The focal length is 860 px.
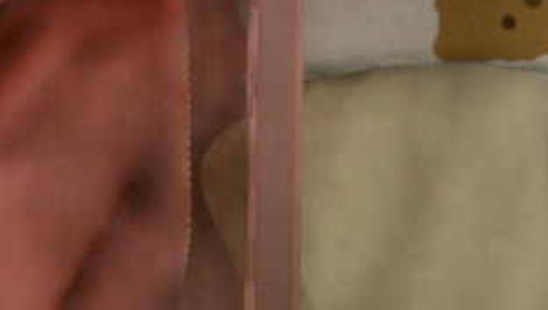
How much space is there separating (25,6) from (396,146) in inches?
3.09

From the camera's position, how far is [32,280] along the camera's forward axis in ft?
0.48

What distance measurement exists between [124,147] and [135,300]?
0.03 metres

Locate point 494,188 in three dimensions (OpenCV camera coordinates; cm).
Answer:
(4.6, 0.7, 17.9)

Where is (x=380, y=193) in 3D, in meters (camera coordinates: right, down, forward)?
(0.022, 0.008, 0.178)

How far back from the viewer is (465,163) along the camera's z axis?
6.99 inches

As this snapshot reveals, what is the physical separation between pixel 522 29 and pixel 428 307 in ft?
0.20

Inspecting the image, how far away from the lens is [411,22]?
17.8 centimetres

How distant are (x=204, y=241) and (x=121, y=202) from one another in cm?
5.0

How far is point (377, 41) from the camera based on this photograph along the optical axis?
0.591ft

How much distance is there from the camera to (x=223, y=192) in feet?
0.58

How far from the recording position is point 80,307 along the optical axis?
15.3 cm

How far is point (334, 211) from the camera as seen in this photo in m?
0.17

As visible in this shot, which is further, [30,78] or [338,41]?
[338,41]

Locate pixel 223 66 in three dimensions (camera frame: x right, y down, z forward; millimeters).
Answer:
(-11, -20, 195)

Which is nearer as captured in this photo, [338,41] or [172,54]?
[172,54]

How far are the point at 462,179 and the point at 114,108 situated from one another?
0.249 feet

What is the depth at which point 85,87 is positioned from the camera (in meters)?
0.14

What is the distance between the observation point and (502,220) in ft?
0.59
